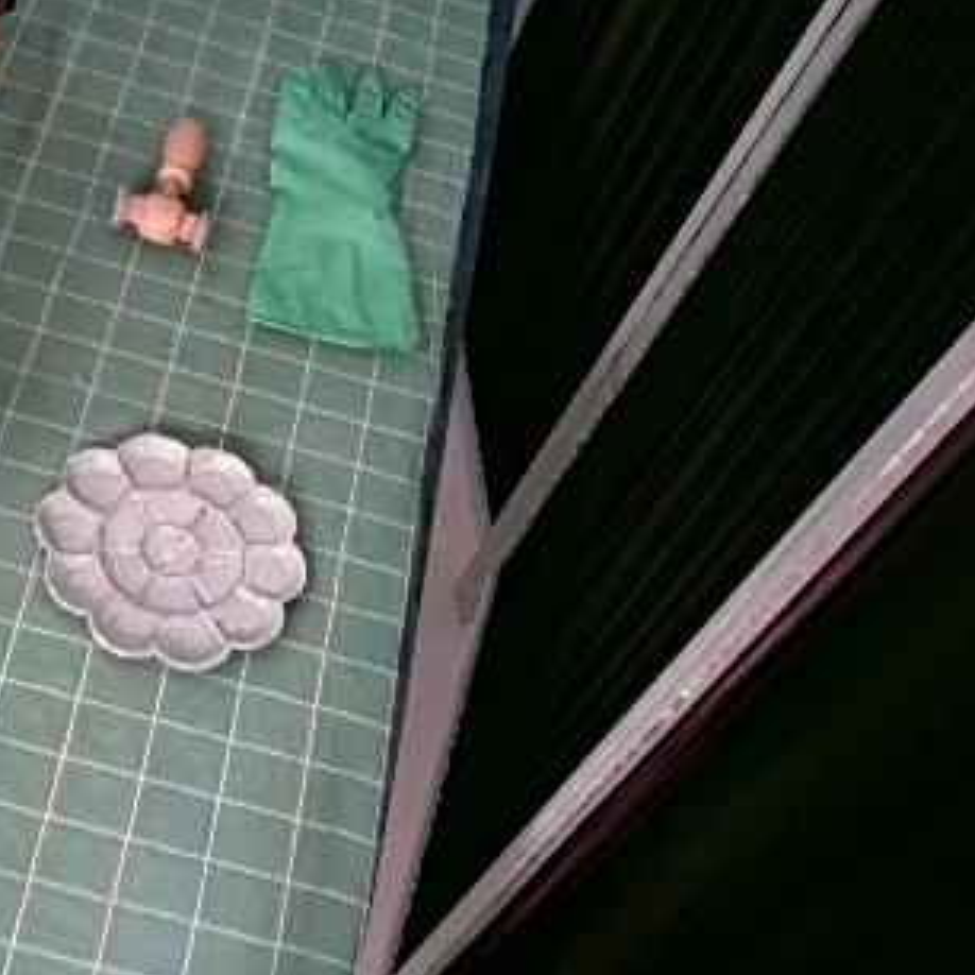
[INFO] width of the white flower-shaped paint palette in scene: 18 cm.
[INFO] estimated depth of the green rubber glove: 129 cm.
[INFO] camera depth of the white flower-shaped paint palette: 112 cm.
